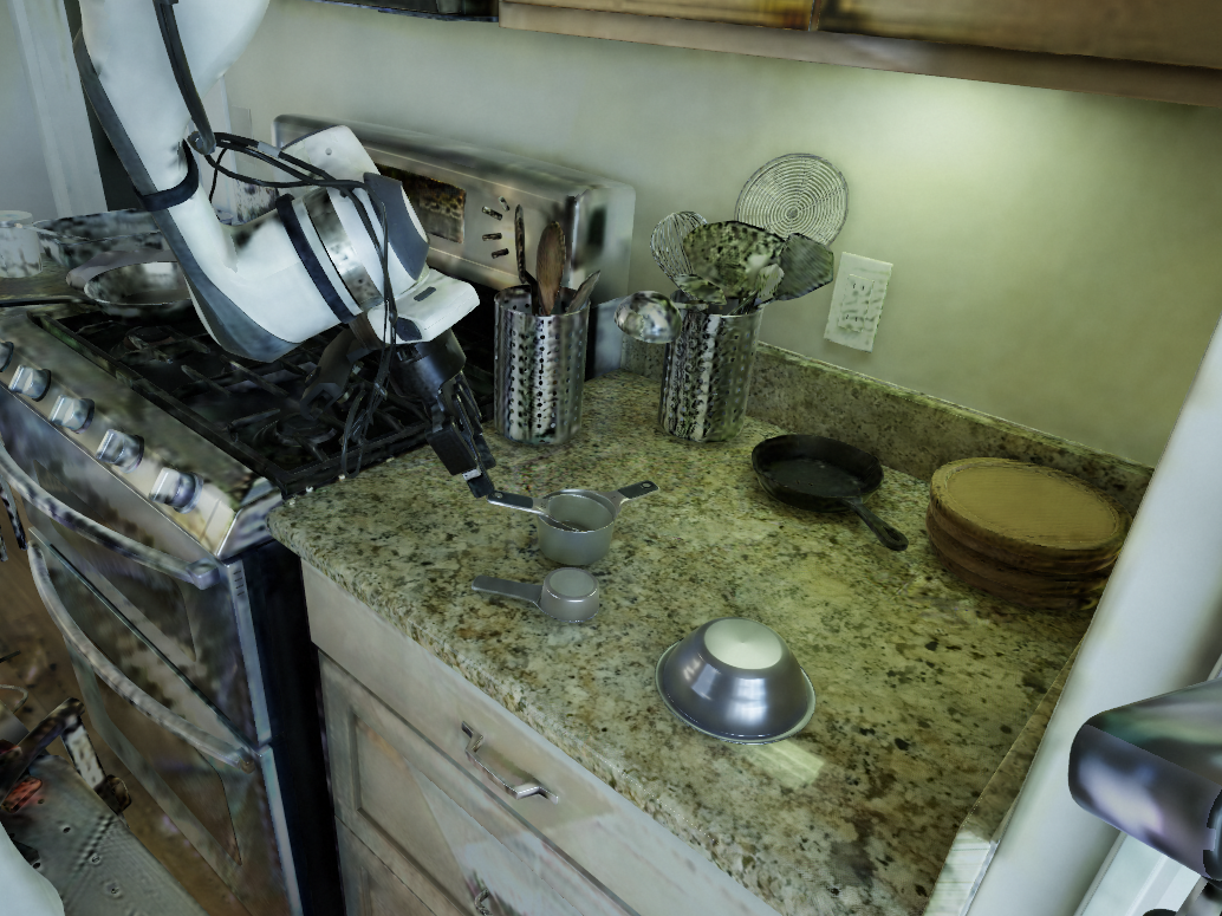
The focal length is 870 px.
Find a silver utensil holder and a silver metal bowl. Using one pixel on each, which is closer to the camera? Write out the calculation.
Silver utensil holder: at (519, 423), depth ≈ 113.3 cm
Silver metal bowl: at (733, 705), depth ≈ 71.5 cm
Comparison: 71.5 < 113.3
Answer: silver metal bowl
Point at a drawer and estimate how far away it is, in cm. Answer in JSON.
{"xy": [377, 900], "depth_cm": 124.1}
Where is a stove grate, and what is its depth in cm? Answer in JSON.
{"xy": [218, 435], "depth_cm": 108.8}
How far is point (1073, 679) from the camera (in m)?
0.454
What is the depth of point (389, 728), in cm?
99.9
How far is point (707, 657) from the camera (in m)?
0.732
